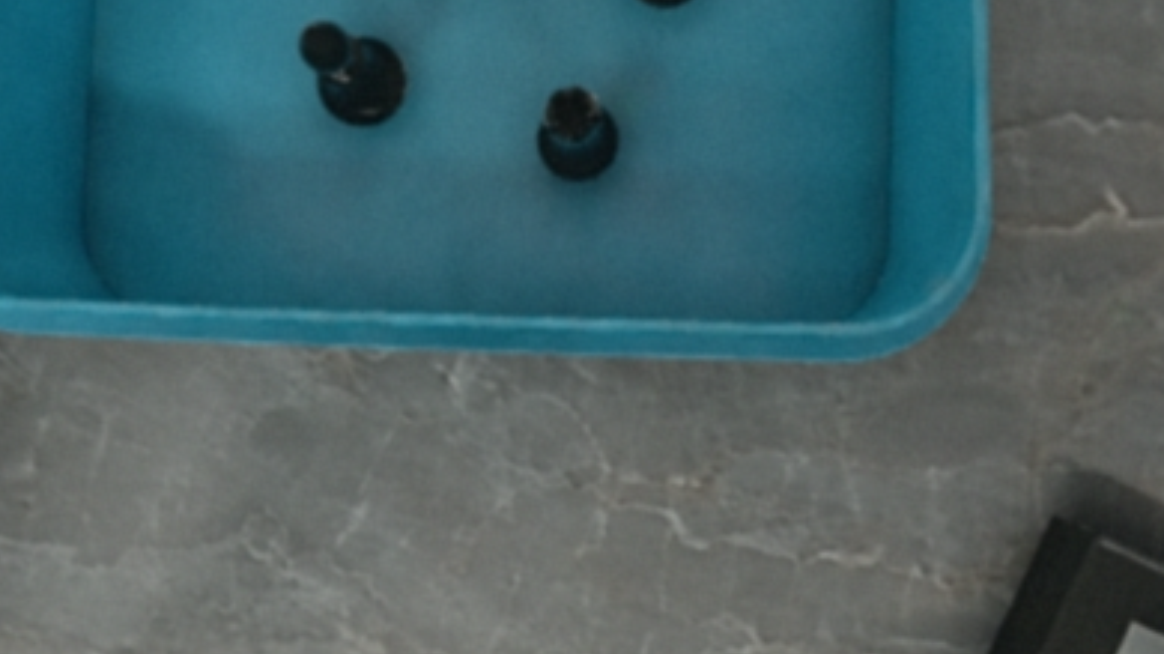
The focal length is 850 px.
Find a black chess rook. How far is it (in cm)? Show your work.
Pixel: (589, 153)
Endpoints: (537, 134), (617, 134)
Apparent span = 617 - 537 = 80 px
Actual span ≈ 1.7 cm
Depth = focal length × actual span / apparent span = 850 × 1.7 / 80 = 18.1 cm
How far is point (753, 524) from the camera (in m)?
0.190
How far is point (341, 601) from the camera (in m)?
0.195
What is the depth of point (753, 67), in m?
0.189
